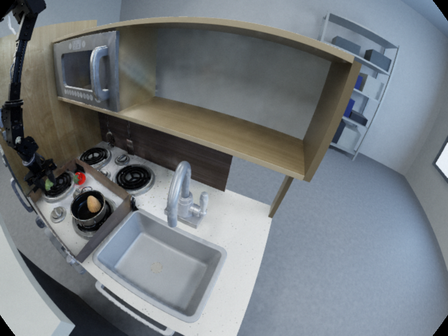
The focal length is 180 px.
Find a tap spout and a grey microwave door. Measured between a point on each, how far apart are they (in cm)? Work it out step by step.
Tap spout: at (185, 171), depth ≈ 30.4 cm
Grey microwave door: at (86, 62), depth ≈ 28.3 cm
Offset in the image plane ≈ 34.1 cm
Depth offset = 30.4 − 28.3 = 2.1 cm
Total distance = √(offset in the image plane² + depth offset²) = √(34.1² + 2.1²) = 34.2 cm
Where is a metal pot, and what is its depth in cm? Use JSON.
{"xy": [85, 219], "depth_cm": 34.5}
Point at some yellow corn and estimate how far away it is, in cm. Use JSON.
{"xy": [95, 207], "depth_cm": 36.2}
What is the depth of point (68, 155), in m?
0.48
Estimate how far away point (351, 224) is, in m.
1.28
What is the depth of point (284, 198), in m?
1.43
